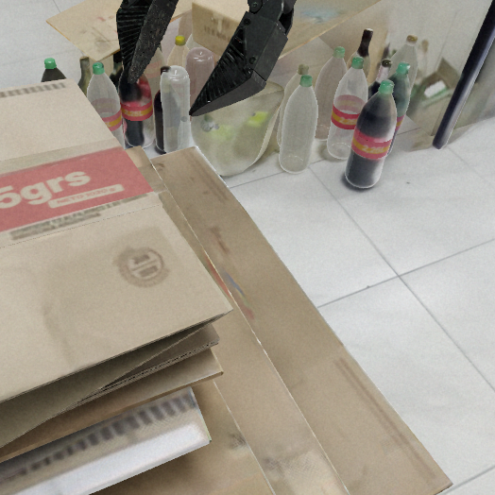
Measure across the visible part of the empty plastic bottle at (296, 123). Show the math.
Real span: about 10.6 cm
Edge pixels: (282, 121), (316, 126)
Span in pixels = sqrt((316 - 282)^2 + (126 - 121)^2) = 34 px
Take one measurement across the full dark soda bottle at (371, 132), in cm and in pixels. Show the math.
Real span: about 11.3 cm
Edge pixels: (355, 127), (391, 139)
Span in pixels = sqrt((391 - 355)^2 + (139 - 127)^2) = 38 px
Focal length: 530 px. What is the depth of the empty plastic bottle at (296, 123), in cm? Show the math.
Distance = focal length * real span / span in pixels = 530 * 10.6 / 34 = 165.2 cm
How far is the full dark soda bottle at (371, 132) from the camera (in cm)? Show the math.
Distance = focal length * real span / span in pixels = 530 * 11.3 / 38 = 157.6 cm
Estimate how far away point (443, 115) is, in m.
1.82
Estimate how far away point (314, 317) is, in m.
0.58
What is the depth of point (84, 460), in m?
0.34
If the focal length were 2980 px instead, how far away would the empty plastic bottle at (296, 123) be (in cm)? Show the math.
Distance = focal length * real span / span in pixels = 2980 * 10.6 / 34 = 929.1 cm
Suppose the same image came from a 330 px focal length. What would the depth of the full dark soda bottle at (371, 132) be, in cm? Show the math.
Distance = focal length * real span / span in pixels = 330 * 11.3 / 38 = 98.1 cm
